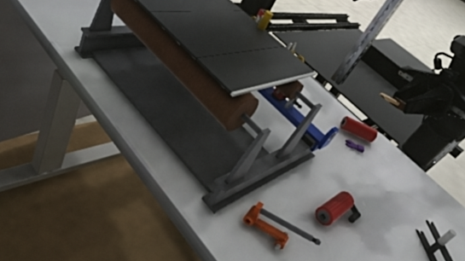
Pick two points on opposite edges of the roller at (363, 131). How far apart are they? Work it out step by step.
Actual span ~ 8.0 cm
Edge pixels: (341, 121), (376, 137)
Apparent span = sqrt((376 - 341)**2 + (137 - 121)**2) = 38 px
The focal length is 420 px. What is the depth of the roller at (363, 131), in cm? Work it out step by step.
Distance from the camera = focal length * actual span / apparent span = 420 * 8.0 / 38 = 88.4 cm
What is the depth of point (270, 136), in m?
0.76
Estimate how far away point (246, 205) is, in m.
0.60
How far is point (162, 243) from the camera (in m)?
1.38
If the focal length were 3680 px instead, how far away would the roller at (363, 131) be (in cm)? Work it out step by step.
Distance from the camera = focal length * actual span / apparent span = 3680 * 8.0 / 38 = 774.7 cm
